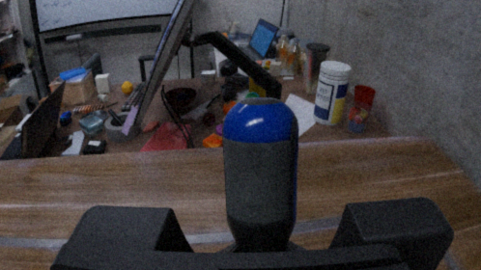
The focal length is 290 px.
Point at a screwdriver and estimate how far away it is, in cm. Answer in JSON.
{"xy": [268, 177], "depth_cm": 11.8}
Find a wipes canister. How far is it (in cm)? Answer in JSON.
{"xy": [324, 109], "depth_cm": 99.3}
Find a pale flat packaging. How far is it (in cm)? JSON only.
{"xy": [75, 149], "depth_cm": 80.9}
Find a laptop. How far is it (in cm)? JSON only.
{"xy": [36, 137], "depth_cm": 69.9}
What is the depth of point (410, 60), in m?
0.843
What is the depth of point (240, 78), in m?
1.254
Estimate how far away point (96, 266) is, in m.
0.038
